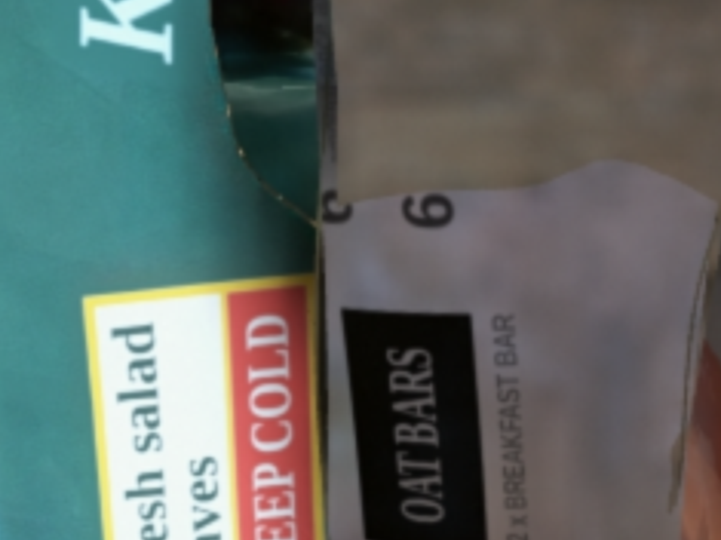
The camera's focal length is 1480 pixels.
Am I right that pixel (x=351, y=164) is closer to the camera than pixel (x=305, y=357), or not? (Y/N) Y
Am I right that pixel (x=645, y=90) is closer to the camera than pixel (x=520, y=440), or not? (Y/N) Y
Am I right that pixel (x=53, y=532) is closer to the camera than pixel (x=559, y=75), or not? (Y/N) N
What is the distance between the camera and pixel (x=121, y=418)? 305 mm
